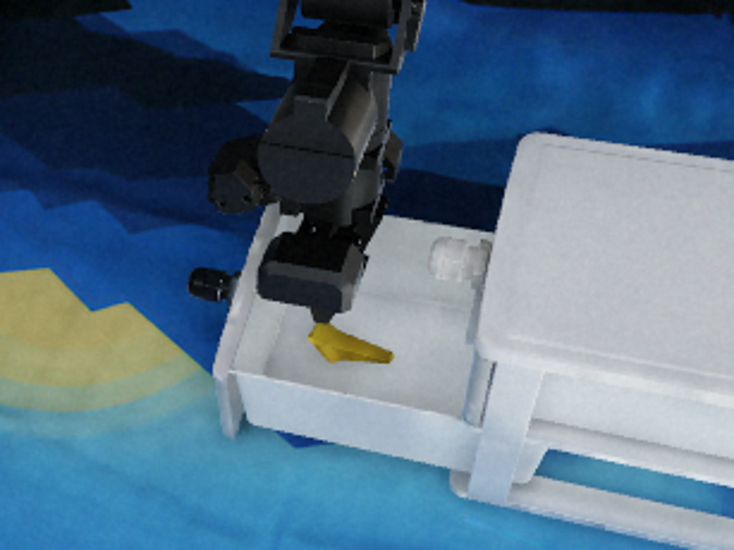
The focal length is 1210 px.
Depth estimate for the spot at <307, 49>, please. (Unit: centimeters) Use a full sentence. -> In camera coordinates, the spot at <307, 49> has a depth of 72 cm.
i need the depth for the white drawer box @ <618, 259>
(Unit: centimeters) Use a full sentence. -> From where the picture was taken, the white drawer box @ <618, 259> is about 76 cm away.
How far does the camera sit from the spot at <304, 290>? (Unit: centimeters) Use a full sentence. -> Along the camera's viewing axis, the spot at <304, 290> is 76 cm out.
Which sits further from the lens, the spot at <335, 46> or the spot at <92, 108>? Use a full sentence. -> Measured from the camera, the farther of the spot at <92, 108> and the spot at <335, 46> is the spot at <92, 108>.
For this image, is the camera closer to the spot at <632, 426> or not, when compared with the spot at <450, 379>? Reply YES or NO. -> YES
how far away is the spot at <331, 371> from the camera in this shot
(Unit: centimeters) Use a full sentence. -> The spot at <331, 371> lies at roughly 93 cm from the camera.
